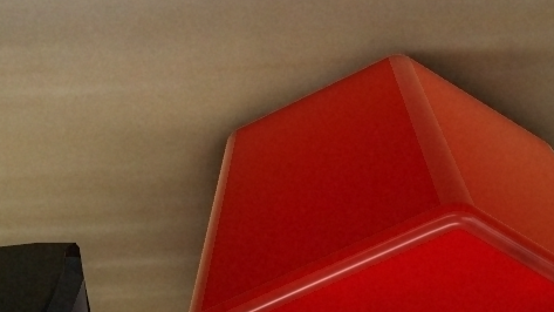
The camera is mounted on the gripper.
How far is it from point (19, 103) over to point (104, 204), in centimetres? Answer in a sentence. Point (19, 103) and point (104, 204) are 1.6 cm apart.
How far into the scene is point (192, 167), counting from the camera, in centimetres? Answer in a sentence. The camera sees point (192, 167) at a depth of 9.5 cm.
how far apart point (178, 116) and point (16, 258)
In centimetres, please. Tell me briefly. Straight-line distance, point (178, 116) to point (16, 258): 3.2 cm.
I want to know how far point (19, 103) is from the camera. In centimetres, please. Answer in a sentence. Looking through the camera, point (19, 103) is about 9.3 cm away.
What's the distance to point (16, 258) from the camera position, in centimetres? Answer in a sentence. The z-distance from the camera to point (16, 258) is 6.5 cm.
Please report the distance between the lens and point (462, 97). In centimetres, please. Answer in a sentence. Point (462, 97) sits 8.6 cm from the camera.
